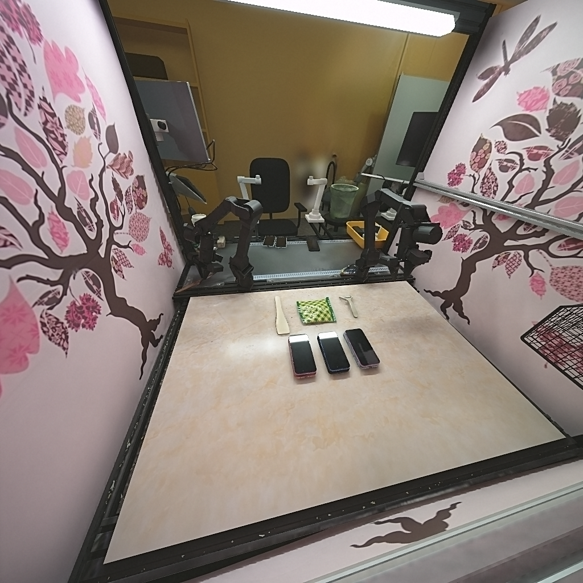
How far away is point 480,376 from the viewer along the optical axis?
627 millimetres

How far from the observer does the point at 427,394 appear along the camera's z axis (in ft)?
1.882

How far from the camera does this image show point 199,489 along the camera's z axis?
401mm

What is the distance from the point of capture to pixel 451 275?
2.798 feet

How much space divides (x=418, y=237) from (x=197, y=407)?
85.8 centimetres

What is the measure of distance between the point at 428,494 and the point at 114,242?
0.999m

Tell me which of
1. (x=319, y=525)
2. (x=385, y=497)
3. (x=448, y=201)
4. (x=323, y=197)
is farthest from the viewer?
(x=323, y=197)

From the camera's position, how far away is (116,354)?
1.613 feet

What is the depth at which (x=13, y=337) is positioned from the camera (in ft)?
0.954

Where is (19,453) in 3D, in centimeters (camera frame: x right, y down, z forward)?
(-41.9, 25.0, 28.8)

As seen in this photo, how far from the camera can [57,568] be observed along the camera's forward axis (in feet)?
1.064

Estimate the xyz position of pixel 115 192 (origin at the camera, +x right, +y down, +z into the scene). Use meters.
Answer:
(-0.501, -0.283, 0.531)

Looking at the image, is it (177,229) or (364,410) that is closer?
(364,410)

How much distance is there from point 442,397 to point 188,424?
736mm

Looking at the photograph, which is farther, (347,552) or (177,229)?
(177,229)

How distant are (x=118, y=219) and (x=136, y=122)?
1.263ft

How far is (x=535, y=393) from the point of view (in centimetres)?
61.1
